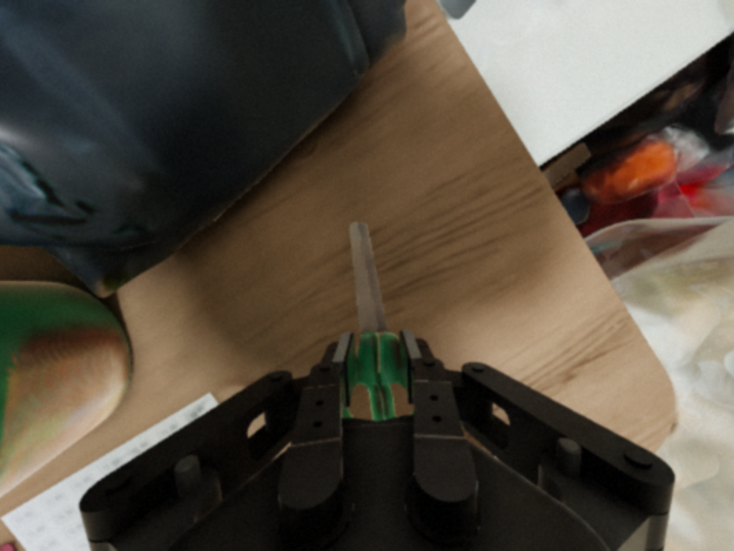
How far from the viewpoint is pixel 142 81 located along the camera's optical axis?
0.557 feet

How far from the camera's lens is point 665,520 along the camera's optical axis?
0.054 meters

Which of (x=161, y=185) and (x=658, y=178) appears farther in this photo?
(x=658, y=178)

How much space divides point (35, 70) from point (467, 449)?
0.264 meters

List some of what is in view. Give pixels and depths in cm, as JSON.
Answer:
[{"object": "black bag", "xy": [112, 265], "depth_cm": 20.4}, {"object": "green scissors", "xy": [369, 328], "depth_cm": 15.0}]

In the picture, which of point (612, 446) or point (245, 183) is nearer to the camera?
point (612, 446)

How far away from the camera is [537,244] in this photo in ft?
0.749

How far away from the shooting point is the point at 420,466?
5.3 centimetres

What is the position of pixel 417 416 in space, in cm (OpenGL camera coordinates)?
(1.4, -3.8, -7.1)

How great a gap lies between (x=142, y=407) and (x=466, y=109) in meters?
0.376

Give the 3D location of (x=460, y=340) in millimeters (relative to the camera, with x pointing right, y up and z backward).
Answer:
(85, -58, -235)

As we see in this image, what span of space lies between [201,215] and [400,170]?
15.7cm

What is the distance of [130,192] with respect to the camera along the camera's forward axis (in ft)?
0.587

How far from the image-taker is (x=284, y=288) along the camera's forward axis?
233 mm

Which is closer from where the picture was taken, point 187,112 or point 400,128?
point 187,112

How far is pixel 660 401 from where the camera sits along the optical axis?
9.37 inches

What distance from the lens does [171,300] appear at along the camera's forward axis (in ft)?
0.770

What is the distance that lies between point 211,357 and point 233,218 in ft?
0.397
